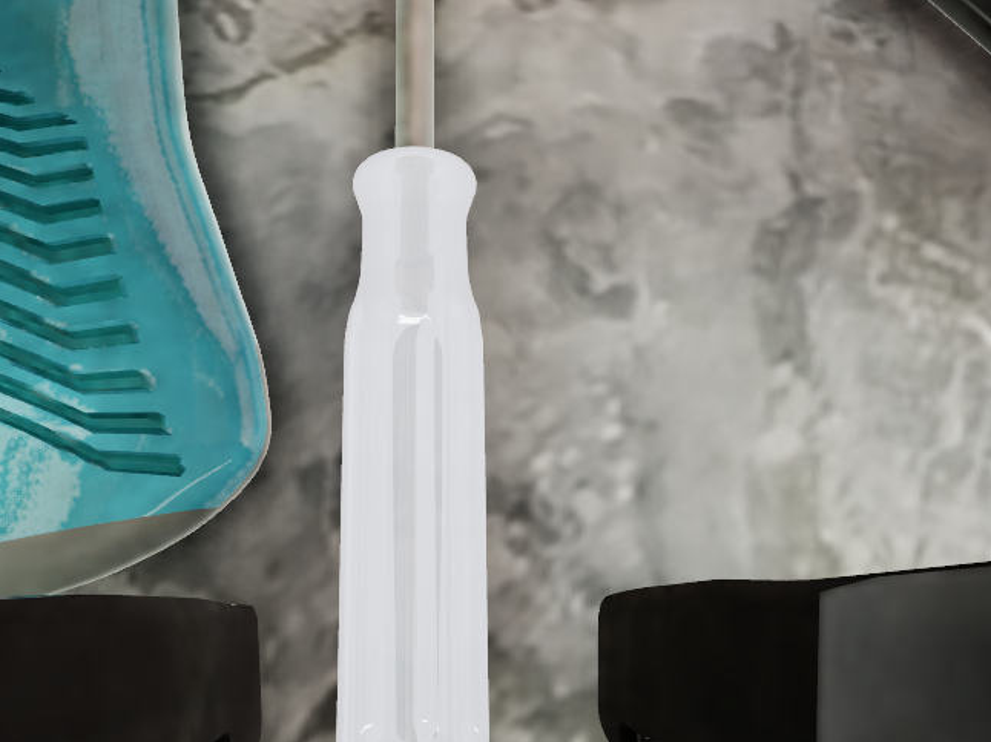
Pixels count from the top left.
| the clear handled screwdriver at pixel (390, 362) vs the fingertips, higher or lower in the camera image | Higher. |
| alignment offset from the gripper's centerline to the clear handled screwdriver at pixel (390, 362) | 0.1 inches to the left, 1.0 inches up. |
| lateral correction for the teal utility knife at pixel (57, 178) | Left. |
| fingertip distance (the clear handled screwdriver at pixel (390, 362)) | 1.2 inches. |
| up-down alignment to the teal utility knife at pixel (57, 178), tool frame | 1.8 inches up. |
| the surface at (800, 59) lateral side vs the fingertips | Right. |
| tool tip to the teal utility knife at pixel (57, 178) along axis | 0.8 inches. |
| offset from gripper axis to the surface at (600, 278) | 0.9 inches to the right, 1.4 inches up. |
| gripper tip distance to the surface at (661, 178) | 2.6 inches. |
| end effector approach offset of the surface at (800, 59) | 1.5 inches. |
